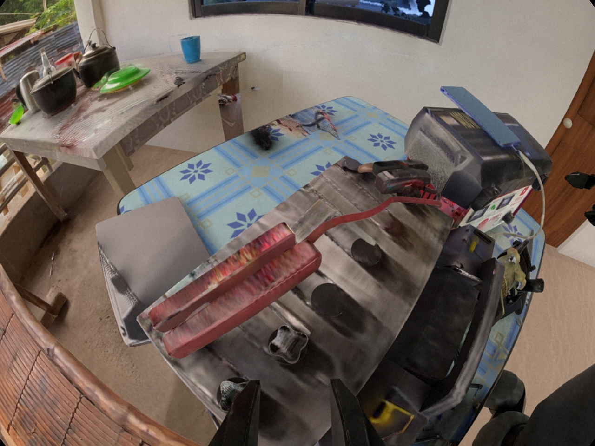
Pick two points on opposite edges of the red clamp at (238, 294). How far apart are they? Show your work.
True size ≈ 3.4 cm
Edges: (217, 264), (253, 316)
Apparent size = √((253 - 217)² + (316 - 264)²) = 63 px
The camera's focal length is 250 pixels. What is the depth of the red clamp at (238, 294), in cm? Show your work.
Distance = focal length × true size / apparent size = 250 × 3.4 / 63 = 13.5 cm
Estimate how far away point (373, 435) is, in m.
0.07
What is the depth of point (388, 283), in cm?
17.0
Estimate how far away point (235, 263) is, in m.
0.13
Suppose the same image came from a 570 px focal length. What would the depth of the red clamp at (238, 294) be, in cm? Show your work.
Distance = focal length × true size / apparent size = 570 × 3.4 / 63 = 30.8 cm
